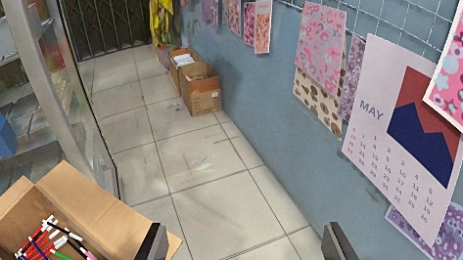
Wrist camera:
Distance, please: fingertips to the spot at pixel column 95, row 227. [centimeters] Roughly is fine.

around 42 cm

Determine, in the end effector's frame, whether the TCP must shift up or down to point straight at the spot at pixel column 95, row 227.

down

